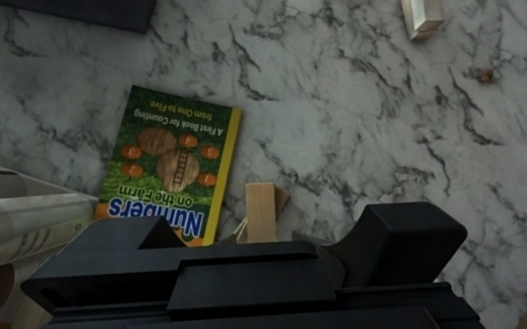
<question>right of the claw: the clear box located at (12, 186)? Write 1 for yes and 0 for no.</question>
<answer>0</answer>
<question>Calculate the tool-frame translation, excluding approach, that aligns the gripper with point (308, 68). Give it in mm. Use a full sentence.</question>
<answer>To line the gripper up with point (308, 68) in its own frame, it should move 65 mm right and 128 mm up.</answer>
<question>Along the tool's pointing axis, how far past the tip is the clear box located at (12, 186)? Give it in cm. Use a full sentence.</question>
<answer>The clear box located at (12, 186) lies ahead of the gripper tips, along the gripper axis, by 4.0 cm.</answer>
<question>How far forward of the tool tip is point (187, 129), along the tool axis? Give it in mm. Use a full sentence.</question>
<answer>Moving straight along its axis, the tool tip reaches the level of point (187, 129) after 104 mm.</answer>
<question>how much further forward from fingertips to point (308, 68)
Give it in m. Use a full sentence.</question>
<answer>In the gripper's forward direction, the gap from the tips to point (308, 68) measures 0.155 m.</answer>
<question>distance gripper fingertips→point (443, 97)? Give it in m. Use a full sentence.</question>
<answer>Measured at the fingertips, my distance to point (443, 97) is 0.292 m.</answer>
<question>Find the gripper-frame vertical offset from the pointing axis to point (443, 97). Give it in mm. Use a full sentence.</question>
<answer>The TCP, moving up or down in the gripper's frame to center on point (443, 97), needs to go 94 mm up.</answer>
